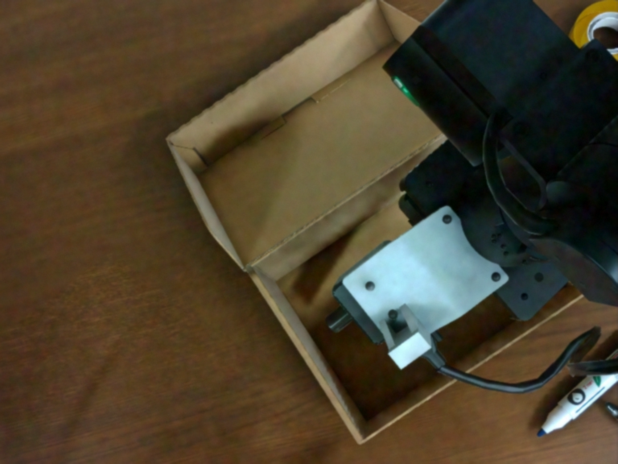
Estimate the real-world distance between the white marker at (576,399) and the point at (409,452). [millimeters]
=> The distance is about 126 mm.
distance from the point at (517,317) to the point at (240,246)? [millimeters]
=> 192 mm or so.
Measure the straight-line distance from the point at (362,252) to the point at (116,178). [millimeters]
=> The distance is about 213 mm.
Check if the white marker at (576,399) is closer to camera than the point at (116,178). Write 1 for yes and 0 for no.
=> 1
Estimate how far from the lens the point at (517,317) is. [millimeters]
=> About 384 mm from the camera.
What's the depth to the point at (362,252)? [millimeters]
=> Its depth is about 561 mm.
